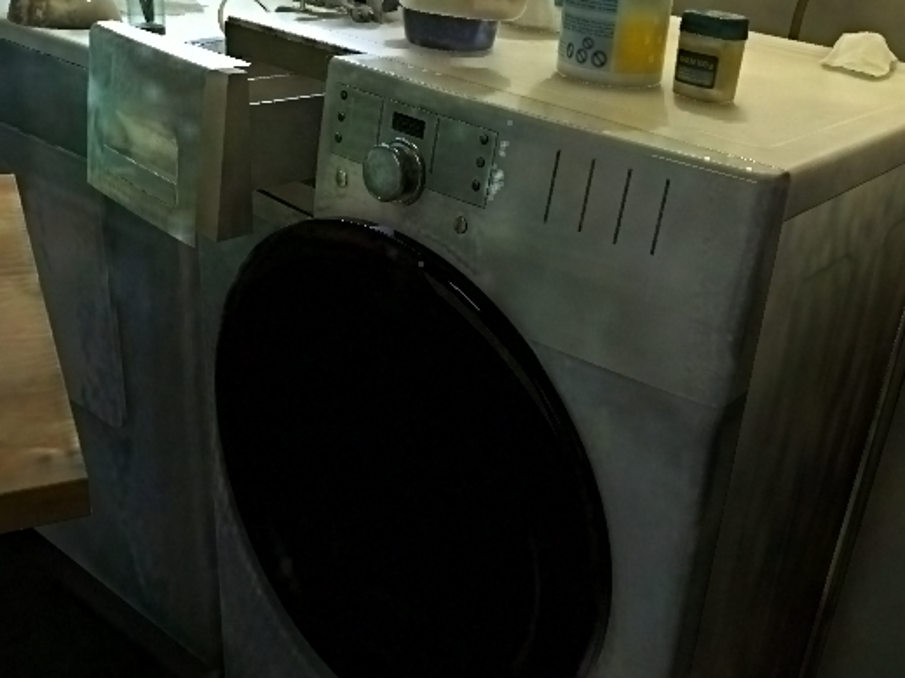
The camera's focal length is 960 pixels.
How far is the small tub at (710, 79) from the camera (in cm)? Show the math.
Real size ≈ 6.0 cm
Opposite edges: (702, 102), (712, 36)
Size in the image = √((712 - 702)² + (102 - 36)²) = 67 px
Depth = focal length · real size / size in the image = 960 · 6.0 / 67 = 86.0 cm
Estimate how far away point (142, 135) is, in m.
0.908
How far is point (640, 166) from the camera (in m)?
0.737
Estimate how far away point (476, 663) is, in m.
0.970
